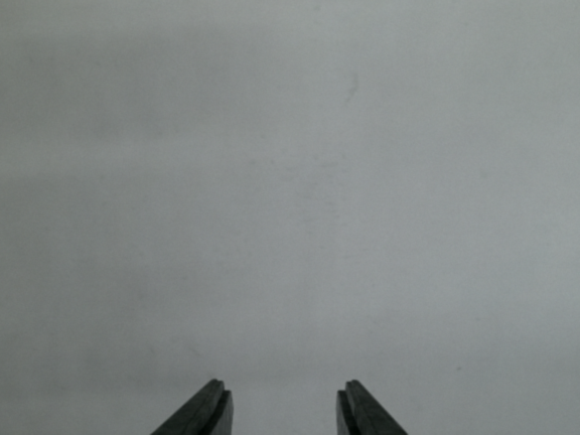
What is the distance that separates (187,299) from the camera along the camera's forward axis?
0.244 meters

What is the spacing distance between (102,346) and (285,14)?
169 mm

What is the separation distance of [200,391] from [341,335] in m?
0.139

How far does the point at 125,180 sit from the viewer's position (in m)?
0.225

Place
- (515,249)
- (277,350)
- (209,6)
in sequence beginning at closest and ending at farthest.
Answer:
1. (209,6)
2. (515,249)
3. (277,350)

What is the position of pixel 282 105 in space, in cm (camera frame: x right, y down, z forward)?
(-0.3, -4.4, 21.2)

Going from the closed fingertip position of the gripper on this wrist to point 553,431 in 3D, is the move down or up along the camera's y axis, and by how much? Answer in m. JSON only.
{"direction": "down", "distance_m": 0.069}

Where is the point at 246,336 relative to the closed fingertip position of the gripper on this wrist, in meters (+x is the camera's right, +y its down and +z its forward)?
(-0.018, 0.019, 0.124)

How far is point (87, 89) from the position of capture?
8.34 inches

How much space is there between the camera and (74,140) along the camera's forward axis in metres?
0.219

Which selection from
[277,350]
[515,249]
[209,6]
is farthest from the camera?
[277,350]

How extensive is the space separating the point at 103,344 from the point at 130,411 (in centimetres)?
3.9

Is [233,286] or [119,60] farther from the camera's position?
[233,286]

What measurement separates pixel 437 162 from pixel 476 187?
2.0cm

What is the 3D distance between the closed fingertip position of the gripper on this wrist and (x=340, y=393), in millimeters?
15

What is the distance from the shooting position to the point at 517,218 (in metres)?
0.225

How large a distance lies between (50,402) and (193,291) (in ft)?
0.316

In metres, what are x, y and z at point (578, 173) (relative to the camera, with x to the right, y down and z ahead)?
(0.117, -0.018, 0.218)

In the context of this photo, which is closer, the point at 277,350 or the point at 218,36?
the point at 218,36

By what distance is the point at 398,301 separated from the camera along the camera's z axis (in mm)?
241

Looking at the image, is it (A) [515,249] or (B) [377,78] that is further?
(A) [515,249]

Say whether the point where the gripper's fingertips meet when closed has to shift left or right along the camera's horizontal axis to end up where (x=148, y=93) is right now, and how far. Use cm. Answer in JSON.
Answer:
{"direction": "left", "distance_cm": 5.3}

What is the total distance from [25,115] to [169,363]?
0.411 feet

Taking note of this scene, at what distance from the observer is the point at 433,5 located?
19.7 centimetres

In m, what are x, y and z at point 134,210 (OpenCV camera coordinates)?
(-0.065, -0.003, 0.229)

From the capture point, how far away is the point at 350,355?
252 millimetres

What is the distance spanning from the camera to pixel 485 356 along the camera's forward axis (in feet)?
0.820
